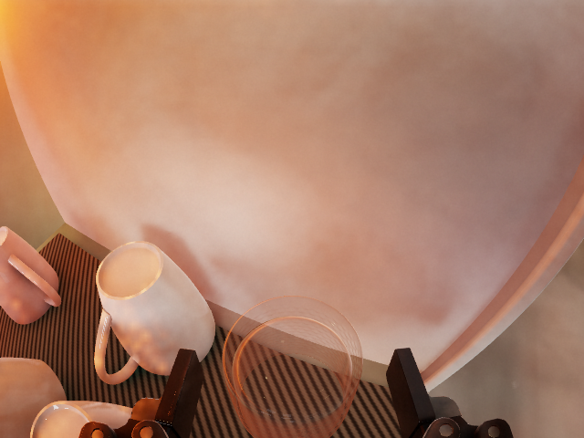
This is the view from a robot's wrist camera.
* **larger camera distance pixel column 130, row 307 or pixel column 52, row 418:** pixel column 130, row 307
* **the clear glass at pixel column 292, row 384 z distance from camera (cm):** 10.3
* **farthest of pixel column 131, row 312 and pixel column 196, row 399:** pixel column 131, row 312
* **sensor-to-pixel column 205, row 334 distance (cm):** 19.2
